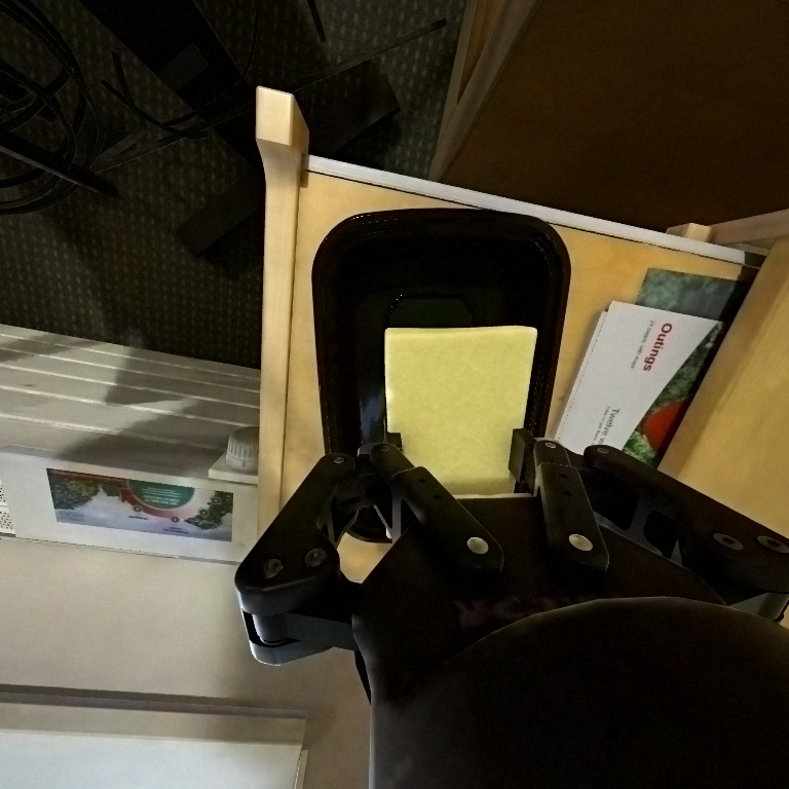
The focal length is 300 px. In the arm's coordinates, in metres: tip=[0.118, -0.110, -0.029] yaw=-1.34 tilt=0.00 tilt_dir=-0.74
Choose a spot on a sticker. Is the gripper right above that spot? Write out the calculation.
Sticker: pixel (124, 498)
Where the gripper would land: (429, 392)
Offset right in the picture ≈ -0.344 m
Offset up in the picture ≈ -0.156 m
Picture right, in the arm's axes = (cos(yaw), sin(yaw)) = (cos(-1.34), sin(-1.34)) = (0.229, -0.973)
Picture up, in the arm's axes = (-sin(yaw), cos(yaw)) = (0.973, 0.229)
Move = offset right × picture right + offset up × picture up = -0.344 × (0.229, -0.973) + (-0.156) × (0.973, 0.229) = (-0.231, 0.299) m
Target = tip + move = (0.118, -0.110) + (-0.231, 0.299) = (-0.113, 0.189) m
Distance to move = √((-0.231)² + 0.299²) = 0.378 m
Lined up (within 0.02 m)? 0.378 ≥ 0.02, so no
